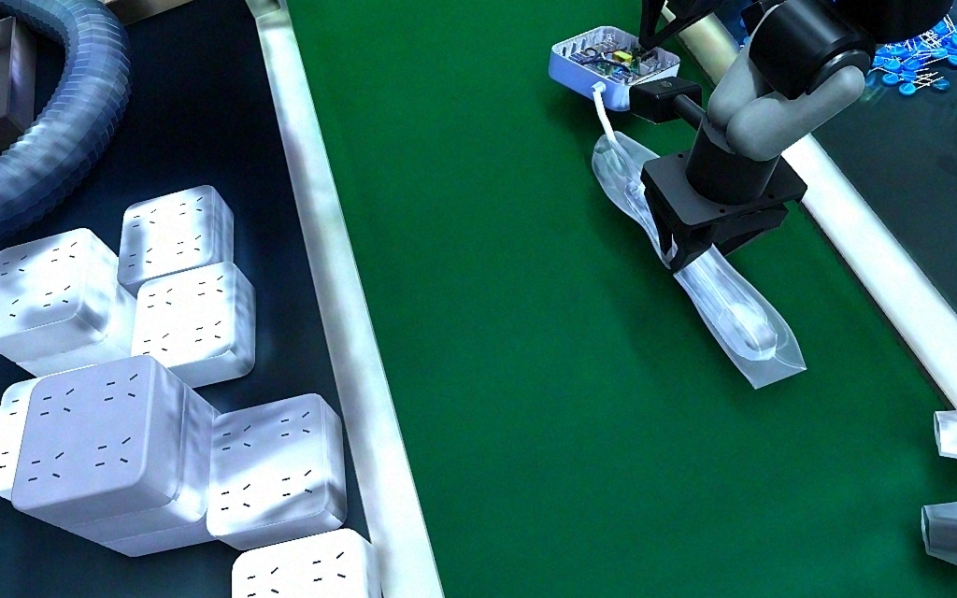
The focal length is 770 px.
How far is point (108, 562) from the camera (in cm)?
61.0
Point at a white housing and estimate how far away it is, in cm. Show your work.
Position in the image: (44, 317)
Endpoints: (58, 234), (58, 352)
Size in pixels = 352 − 234 = 118 px
Real size ≈ 10.6 cm
Distance = focal length × real size ÷ size in pixels = 770 × 10.6 ÷ 118 = 69.2 cm
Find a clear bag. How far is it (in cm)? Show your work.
Position in the image: (758, 320)
Endpoints: (716, 339), (767, 300)
Size in pixels = √((767 − 716)² + (339 − 300)²) = 64 px
Real size ≈ 4.8 cm
Distance = focal length × real size ÷ size in pixels = 770 × 4.8 ÷ 64 = 57.8 cm
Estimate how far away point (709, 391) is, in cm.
59.7
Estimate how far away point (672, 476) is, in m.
0.568
